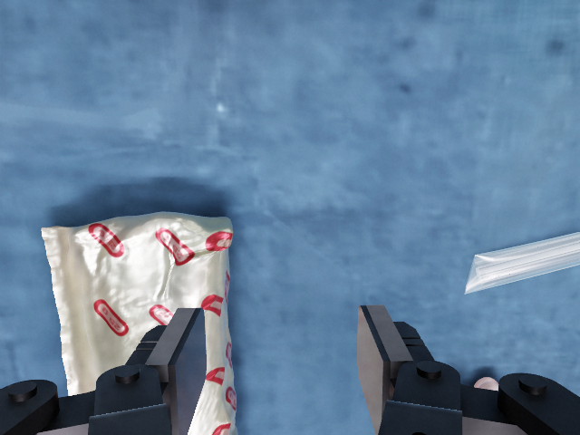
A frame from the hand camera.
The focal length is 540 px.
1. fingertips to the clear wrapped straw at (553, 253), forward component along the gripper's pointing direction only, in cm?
approximately 11.8 centimeters
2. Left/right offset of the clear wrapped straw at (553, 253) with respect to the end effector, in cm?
right by 13.3 centimeters
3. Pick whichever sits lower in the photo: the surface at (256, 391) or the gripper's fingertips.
the surface at (256, 391)
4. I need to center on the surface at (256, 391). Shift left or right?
left
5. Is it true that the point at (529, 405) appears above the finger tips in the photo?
no
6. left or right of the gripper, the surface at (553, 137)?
right
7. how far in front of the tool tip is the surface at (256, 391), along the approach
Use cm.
approximately 14.3 centimeters
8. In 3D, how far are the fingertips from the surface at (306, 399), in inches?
approximately 6.9 inches
